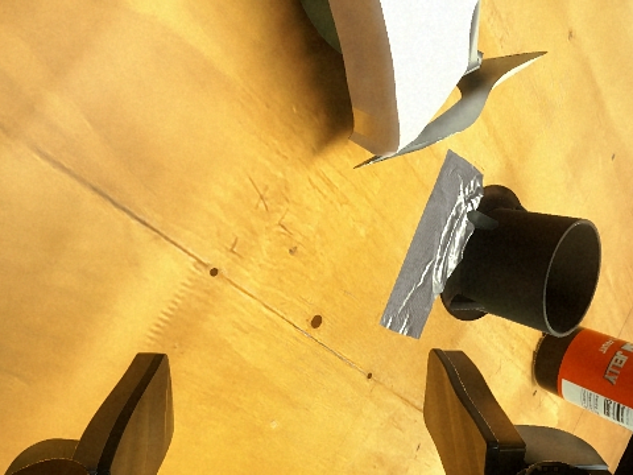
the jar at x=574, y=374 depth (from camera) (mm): 444
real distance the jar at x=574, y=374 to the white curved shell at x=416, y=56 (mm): 380
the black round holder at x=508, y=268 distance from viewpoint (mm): 322
